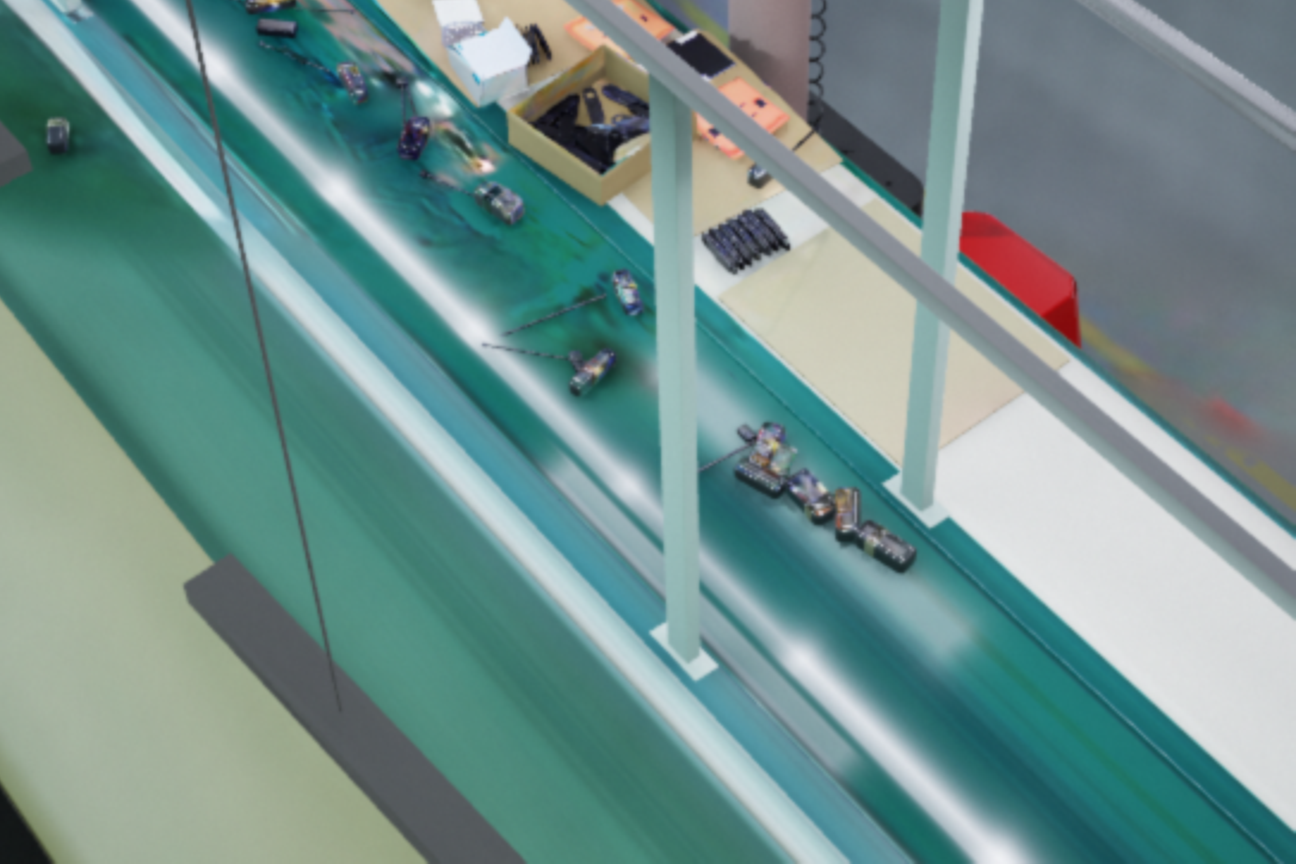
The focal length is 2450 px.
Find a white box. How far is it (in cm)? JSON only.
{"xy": [507, 60], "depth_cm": 449.5}
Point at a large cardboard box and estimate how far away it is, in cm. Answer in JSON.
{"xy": [638, 149], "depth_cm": 430.7}
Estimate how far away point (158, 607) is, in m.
3.808
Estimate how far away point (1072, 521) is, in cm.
380.9
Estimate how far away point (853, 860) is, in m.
3.442
